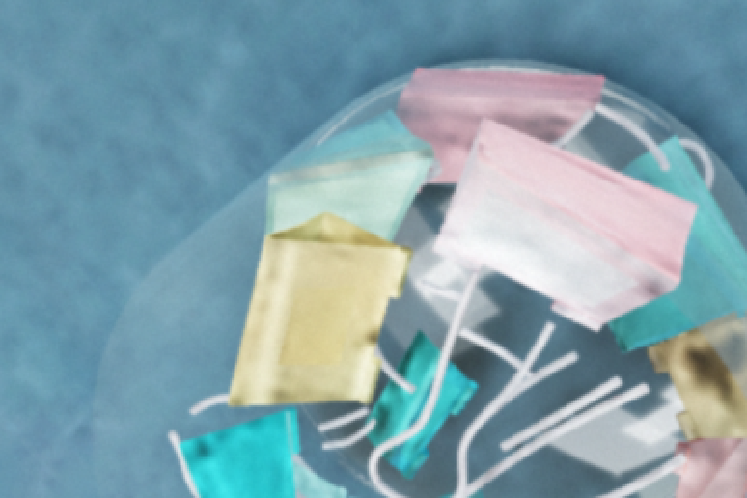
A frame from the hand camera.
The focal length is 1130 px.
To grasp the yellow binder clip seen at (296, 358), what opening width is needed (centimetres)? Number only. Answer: 2.0
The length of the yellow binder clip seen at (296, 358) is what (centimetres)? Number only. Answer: 3.0
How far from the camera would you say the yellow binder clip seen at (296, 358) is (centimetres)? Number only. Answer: 17.6
